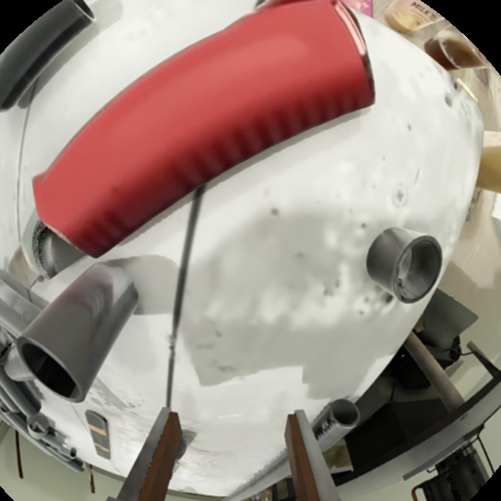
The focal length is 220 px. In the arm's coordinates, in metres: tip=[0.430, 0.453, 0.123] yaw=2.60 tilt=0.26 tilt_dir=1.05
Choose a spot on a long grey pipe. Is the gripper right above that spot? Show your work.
Long grey pipe: pixel (260, 480)
Where the gripper would land: (233, 379)
Gap right in the image ≈ 0.023 m
Gap up in the image ≈ -0.172 m
Image right, in the arm's axes = (cos(yaw), sin(yaw)) = (cos(2.60), sin(2.60)) = (-0.857, 0.516)
Image up, in the arm's axes = (-sin(yaw), cos(yaw)) = (-0.516, -0.857)
Move = gap right × image right + gap up × image up = 0.023 × (-0.857, 0.516) + (-0.172) × (-0.516, -0.857) = (0.069, 0.159) m
Goal = tip + move = (0.430, 0.453) + (0.069, 0.159) = (0.499, 0.612) m
Length of the move = √(0.069² + 0.159²) = 0.173 m
Lined up (within 0.02 m)? 0.173 ≥ 0.02, so no
